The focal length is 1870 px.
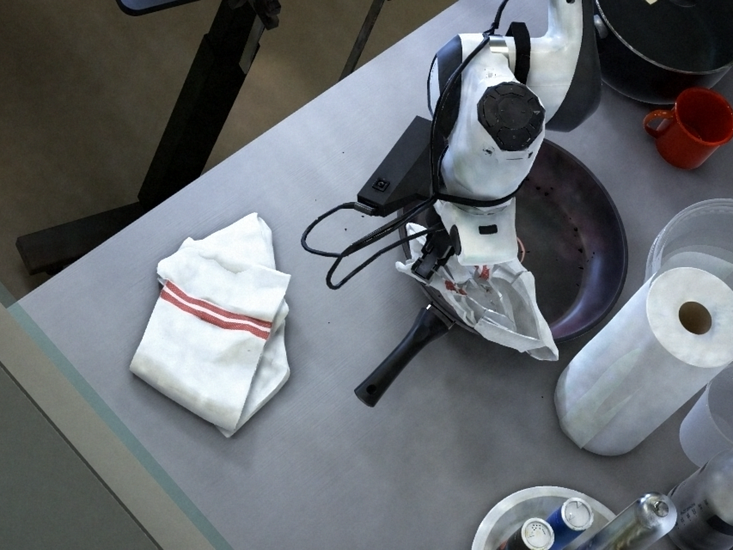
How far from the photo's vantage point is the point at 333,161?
2.406 metres

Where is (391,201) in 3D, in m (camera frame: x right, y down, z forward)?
(0.027, -0.079, 2.006)

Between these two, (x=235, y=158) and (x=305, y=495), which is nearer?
(x=305, y=495)

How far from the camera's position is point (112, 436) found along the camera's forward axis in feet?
2.537

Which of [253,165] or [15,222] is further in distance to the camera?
[15,222]

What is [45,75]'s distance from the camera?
340.8 cm

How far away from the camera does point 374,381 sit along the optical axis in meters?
2.179

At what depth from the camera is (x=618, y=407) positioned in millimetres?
2219

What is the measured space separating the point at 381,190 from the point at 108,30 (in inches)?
63.27

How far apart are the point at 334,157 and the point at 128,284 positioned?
13.34 inches

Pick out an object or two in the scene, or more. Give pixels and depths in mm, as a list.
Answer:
- red mug [693, 139]: 2497 mm
- folded white red striped towel [192, 355]: 2204 mm
- white paper towel roll [694, 346]: 2101 mm

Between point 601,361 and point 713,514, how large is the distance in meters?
0.224

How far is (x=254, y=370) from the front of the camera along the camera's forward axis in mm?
2220

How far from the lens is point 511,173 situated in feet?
6.267

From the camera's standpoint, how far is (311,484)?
219.5 centimetres

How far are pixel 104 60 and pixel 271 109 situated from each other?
32.3cm

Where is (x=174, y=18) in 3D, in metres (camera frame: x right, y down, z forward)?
(-0.365, -0.487, 3.549)

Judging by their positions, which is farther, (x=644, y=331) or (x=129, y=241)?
(x=129, y=241)
